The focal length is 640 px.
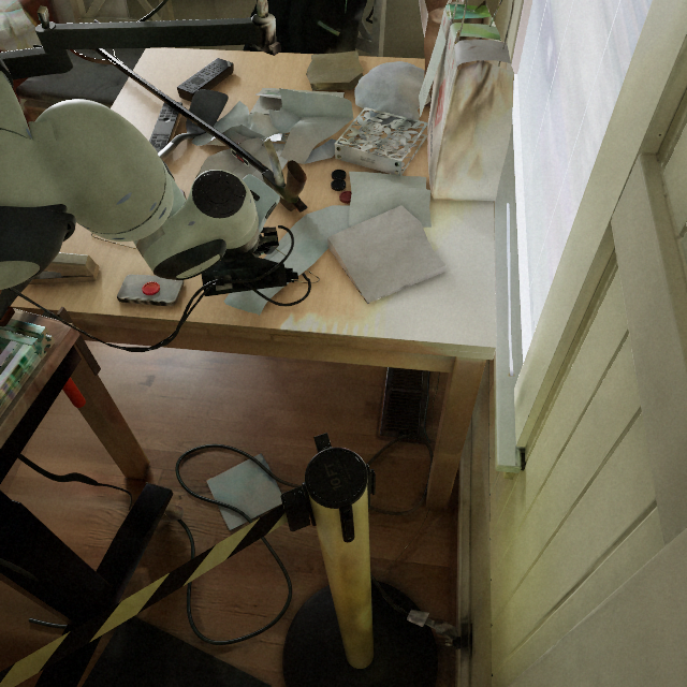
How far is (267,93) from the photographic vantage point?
149.1cm

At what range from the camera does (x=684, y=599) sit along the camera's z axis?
0.385 metres

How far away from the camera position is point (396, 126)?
139.3cm

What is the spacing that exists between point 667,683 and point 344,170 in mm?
1147

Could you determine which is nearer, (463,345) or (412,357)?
(463,345)

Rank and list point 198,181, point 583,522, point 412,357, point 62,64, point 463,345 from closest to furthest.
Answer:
point 583,522, point 62,64, point 198,181, point 463,345, point 412,357

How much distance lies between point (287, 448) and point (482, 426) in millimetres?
574

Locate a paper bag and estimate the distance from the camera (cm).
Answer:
(479,47), 108.5 cm

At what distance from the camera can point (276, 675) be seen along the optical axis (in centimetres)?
145.7

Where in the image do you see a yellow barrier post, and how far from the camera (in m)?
(349,651), 1.261 m

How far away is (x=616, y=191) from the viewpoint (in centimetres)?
60.2

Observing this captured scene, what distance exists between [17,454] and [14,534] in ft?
0.502

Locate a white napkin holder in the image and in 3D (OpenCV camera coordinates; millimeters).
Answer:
[373, 158], at (62, -389, 1337)

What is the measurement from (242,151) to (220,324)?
1.385ft

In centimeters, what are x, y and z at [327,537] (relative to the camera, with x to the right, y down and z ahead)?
(-1.7, 21.6, 70.9)

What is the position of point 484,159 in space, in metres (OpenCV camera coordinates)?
(0.271, -0.353, 1.222)

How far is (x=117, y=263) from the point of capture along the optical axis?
1.215 meters

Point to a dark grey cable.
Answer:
[277,558]

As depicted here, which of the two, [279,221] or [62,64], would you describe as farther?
[279,221]

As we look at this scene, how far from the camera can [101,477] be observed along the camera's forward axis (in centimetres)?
176.4

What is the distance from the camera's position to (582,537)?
2.181ft
